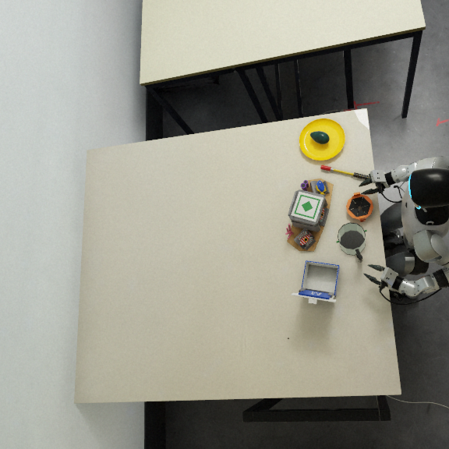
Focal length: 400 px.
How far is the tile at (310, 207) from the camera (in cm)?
163.2
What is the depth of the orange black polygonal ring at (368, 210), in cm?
161.5
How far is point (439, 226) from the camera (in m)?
1.267
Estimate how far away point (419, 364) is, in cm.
218.7
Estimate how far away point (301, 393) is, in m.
1.524
